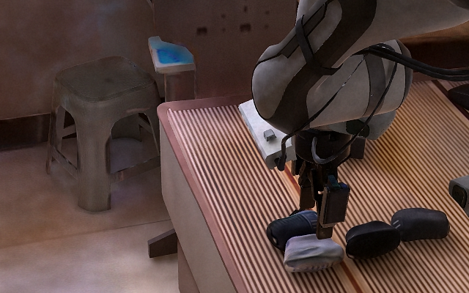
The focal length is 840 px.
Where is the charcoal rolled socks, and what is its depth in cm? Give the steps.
Pixel: (402, 220)
Endpoints: (418, 207), (421, 239)
Apparent span = √((421 - 418)² + (239 - 207)²) = 32 px
Actual span ≈ 4.9 cm
Depth = focal length · actual span / apparent span = 840 · 4.9 / 32 = 128.6 cm
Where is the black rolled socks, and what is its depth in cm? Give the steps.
Pixel: (360, 247)
Endpoints: (367, 222), (377, 257)
Apparent span = √((377 - 367)² + (257 - 222)²) = 36 px
Actual span ≈ 5.2 cm
Depth = focal length · actual span / apparent span = 840 · 5.2 / 36 = 121.3 cm
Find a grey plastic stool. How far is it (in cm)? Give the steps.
Pixel: (103, 92)
Endpoints: (103, 58), (103, 210)
Apparent span = 210 - 58 = 152 px
Actual span ≈ 39.2 cm
Depth = focal length · actual span / apparent span = 840 · 39.2 / 152 = 216.6 cm
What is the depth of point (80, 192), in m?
2.079
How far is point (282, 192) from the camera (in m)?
1.372
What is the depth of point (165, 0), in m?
1.613
